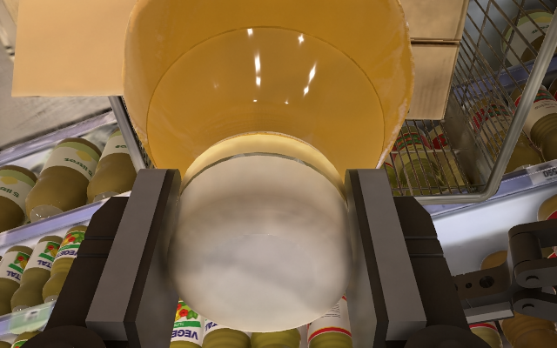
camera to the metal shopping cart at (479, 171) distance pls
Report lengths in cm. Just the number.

88.2

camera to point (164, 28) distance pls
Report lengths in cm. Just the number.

12.0

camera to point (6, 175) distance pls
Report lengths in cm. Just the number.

162.4

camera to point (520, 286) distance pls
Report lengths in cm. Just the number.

23.5

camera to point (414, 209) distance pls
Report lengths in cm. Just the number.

9.9

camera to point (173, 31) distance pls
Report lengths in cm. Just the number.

11.7

